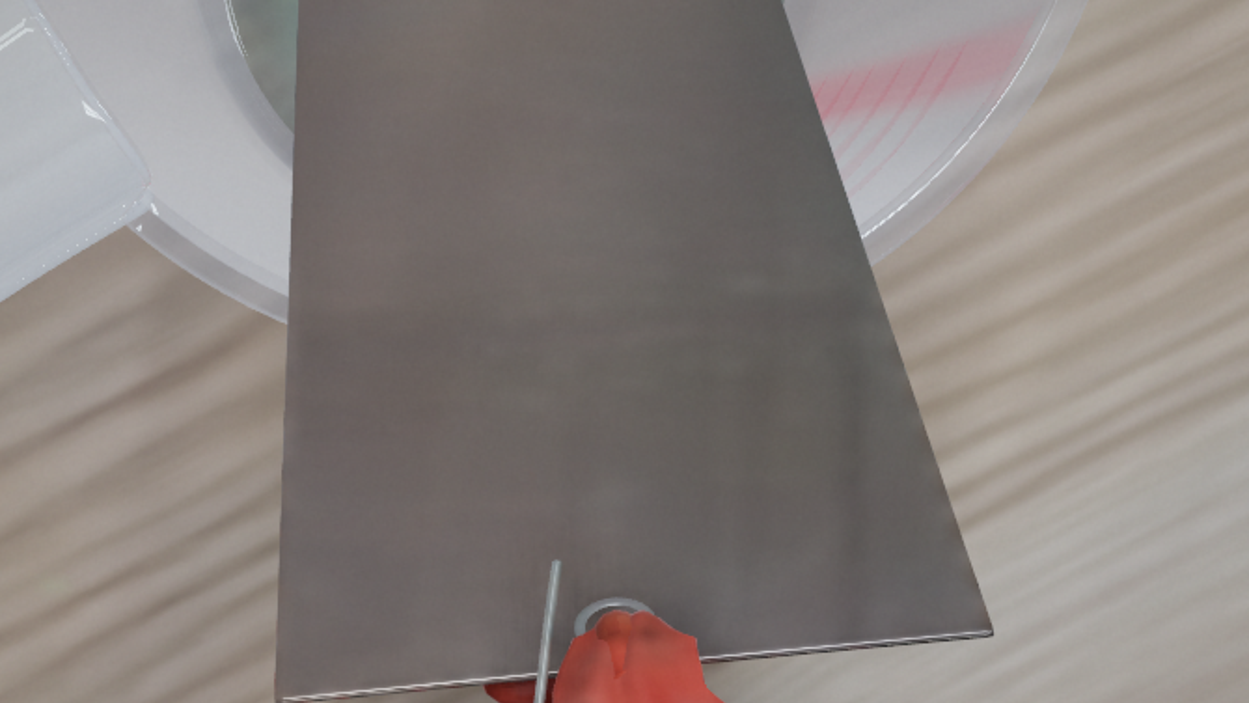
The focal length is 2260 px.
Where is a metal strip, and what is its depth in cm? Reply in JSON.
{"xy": [696, 345], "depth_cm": 16.3}
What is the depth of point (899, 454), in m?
0.15
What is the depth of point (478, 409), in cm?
15.8
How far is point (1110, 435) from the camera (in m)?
0.27
